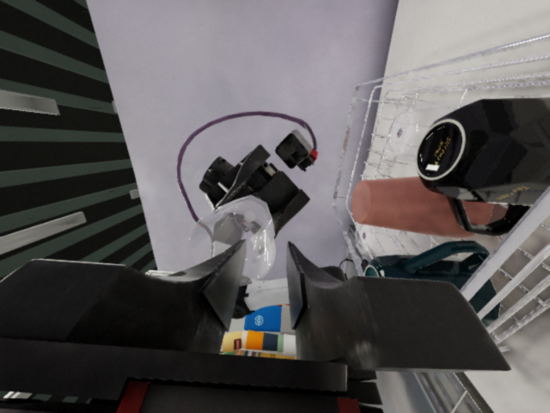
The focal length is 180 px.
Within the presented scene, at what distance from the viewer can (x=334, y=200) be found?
54.2 cm

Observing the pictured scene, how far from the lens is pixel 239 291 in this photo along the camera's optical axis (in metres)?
0.486

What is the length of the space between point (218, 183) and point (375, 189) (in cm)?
19.8

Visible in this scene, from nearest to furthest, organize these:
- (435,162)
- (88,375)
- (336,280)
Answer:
(88,375), (336,280), (435,162)

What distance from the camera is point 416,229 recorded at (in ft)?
0.746

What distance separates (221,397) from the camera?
0.89 inches

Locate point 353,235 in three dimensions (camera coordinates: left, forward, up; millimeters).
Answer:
(-302, 686, -111)

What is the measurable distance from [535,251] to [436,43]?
37.2 centimetres

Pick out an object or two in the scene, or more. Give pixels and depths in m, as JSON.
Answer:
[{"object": "clear dish rack", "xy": [526, 59], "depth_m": 0.133}]

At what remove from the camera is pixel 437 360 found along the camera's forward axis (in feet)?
0.085

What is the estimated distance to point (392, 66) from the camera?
1.543ft

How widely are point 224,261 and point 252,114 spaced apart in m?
0.290

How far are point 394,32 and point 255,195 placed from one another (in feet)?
1.950

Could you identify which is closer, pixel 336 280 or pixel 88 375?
pixel 88 375

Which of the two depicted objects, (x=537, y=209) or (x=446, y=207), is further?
(x=446, y=207)

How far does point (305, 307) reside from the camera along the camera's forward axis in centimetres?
7.5

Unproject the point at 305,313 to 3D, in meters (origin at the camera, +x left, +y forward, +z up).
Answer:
(-0.013, 0.078, -0.047)

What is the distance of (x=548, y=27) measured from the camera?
0.596ft
